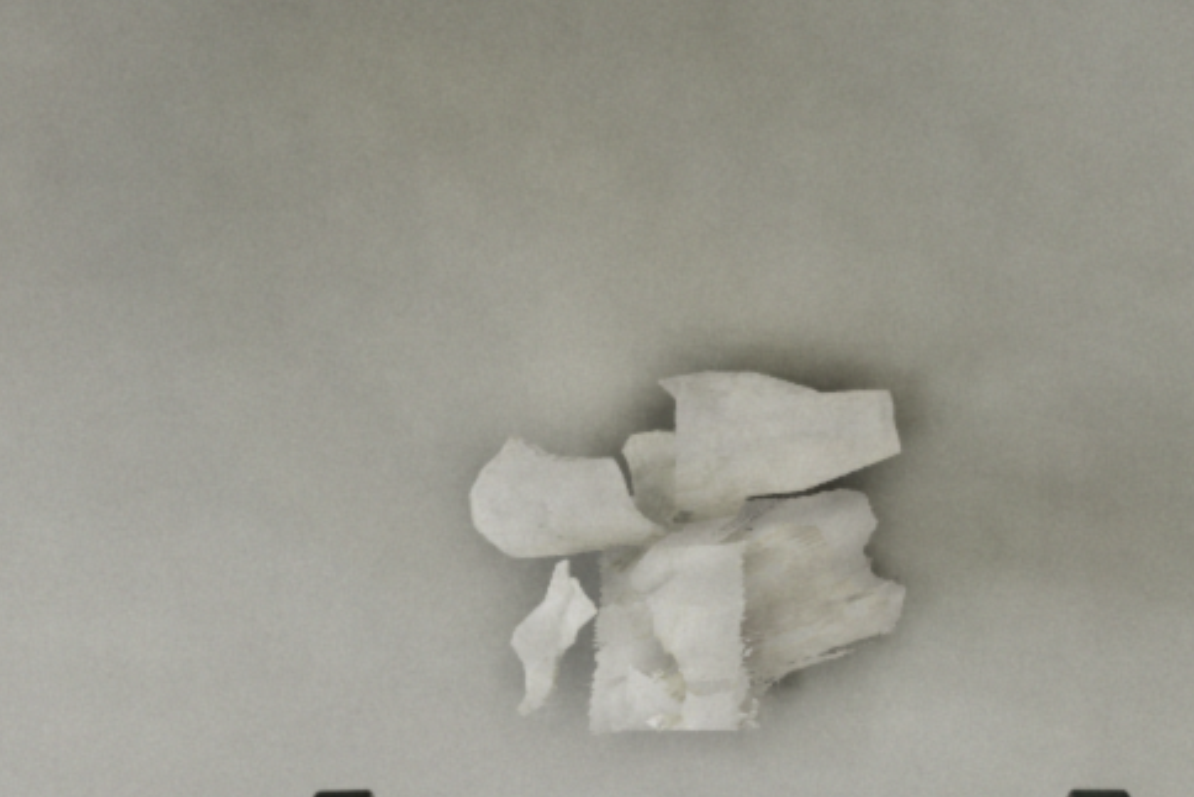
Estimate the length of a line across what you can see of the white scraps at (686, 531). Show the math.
True size: about 5.7 cm
Endpoints: (681, 375), (693, 729)
Apparent size = sqrt((693 - 681)^2 + (729 - 375)^2) = 354 px
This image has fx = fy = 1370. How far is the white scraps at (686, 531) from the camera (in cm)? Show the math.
Distance = focal length * true size / apparent size = 1370 * 5.7 / 354 = 22.1 cm
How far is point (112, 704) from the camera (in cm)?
25.5
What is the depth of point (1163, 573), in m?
0.241
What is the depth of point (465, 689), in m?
0.253
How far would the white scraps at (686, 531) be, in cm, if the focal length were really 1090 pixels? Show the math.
Distance = focal length * true size / apparent size = 1090 * 5.7 / 354 = 17.6 cm
